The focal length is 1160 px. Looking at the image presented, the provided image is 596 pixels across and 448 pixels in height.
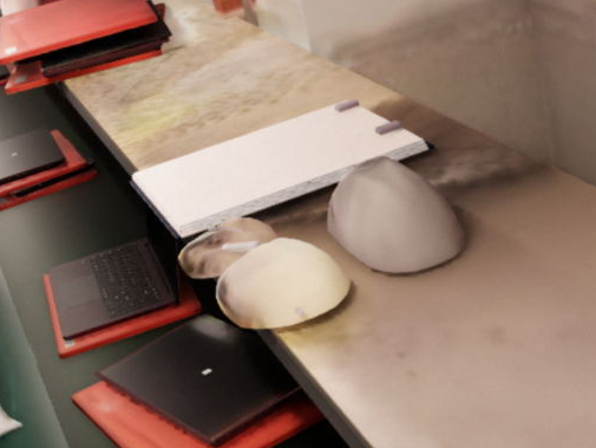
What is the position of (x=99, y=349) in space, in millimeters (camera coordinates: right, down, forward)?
(-355, 224, 2069)

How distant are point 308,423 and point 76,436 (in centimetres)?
38.7

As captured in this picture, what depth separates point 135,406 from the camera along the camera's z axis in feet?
6.020

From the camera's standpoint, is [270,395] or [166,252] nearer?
[270,395]

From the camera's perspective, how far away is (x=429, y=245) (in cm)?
100.4

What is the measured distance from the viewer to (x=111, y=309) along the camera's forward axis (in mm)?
2148

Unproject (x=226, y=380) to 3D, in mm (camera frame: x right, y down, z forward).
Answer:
(-112, 243, 1801)

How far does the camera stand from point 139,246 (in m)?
2.396

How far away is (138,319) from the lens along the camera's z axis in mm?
2117

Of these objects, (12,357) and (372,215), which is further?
(12,357)

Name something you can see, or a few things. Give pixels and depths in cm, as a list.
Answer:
- open grey laptop [130,284]: 223.1 cm

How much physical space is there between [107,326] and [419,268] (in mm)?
1198

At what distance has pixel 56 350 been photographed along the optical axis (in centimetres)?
210.4

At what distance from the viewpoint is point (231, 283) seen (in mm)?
1008

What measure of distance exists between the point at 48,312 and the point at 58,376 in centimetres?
27.8

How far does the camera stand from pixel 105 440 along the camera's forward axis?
178.2 centimetres

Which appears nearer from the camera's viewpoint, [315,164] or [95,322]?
[315,164]

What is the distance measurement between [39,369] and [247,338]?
15.99 inches
